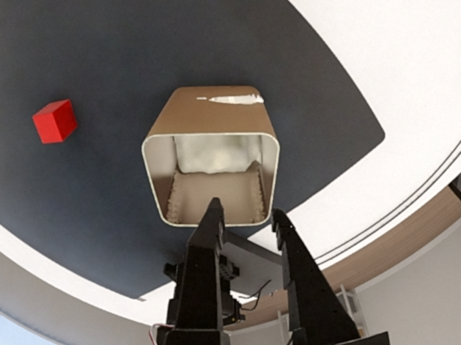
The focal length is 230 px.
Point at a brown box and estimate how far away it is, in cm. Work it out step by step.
Position in the image: (177, 115)
Opposite edges: (143, 157), (278, 155)
Size in the image = sqrt((278 - 143)**2 + (157 - 155)**2) = 135 px
Real size ~ 7.9 cm
Depth = focal length * real size / size in the image = 230 * 7.9 / 135 = 13.5 cm
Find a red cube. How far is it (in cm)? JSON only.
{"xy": [59, 125], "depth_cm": 15.7}
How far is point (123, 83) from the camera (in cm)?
17.0
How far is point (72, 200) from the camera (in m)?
0.24
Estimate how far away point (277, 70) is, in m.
0.17
